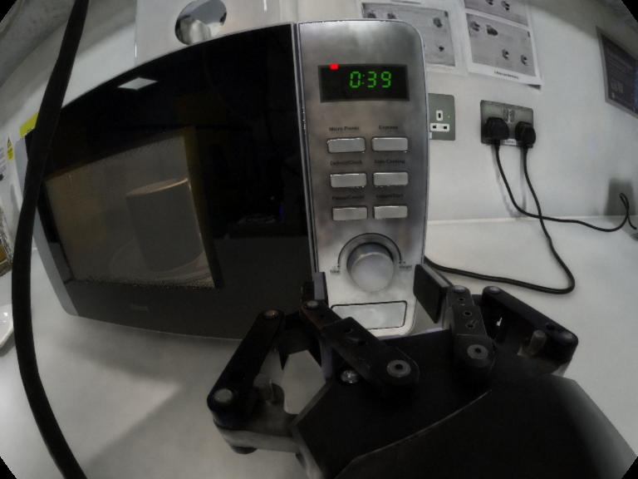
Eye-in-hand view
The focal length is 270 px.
* **camera depth of the spot at pixel [390, 160]:** 158 mm
* **closer one (the power cord at [434, 264], the black plug at [525, 134]):** the power cord
* **the socket at [526, 114] depth value:** 390 mm
* **the spot at pixel [228, 4] depth estimate:** 245 mm
* **closer one (the spot at pixel [131, 139], the spot at pixel [359, 55]):** the spot at pixel [359, 55]
* **the spot at pixel [252, 22] camera depth:** 259 mm
* **the spot at pixel [497, 69] depth (from camera):** 363 mm
* **the spot at pixel [163, 291] range from camera:** 206 mm
